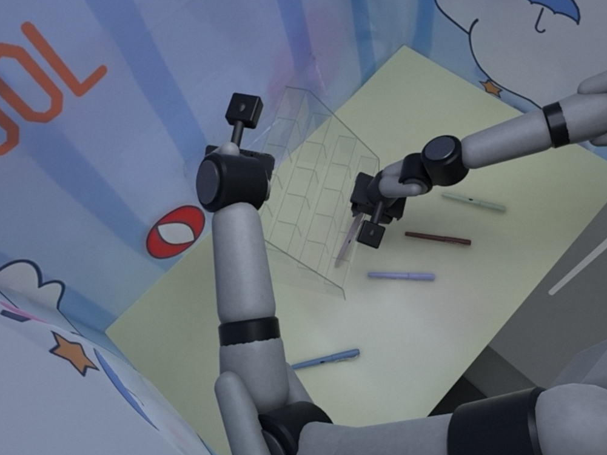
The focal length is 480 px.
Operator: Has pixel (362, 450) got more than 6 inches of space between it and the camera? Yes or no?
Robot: yes
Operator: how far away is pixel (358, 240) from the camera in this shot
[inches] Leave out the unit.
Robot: 33.2
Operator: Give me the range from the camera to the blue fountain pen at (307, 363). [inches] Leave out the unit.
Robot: 37.5
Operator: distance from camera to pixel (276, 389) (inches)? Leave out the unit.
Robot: 18.3
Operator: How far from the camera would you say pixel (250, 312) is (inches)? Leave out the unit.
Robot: 18.7
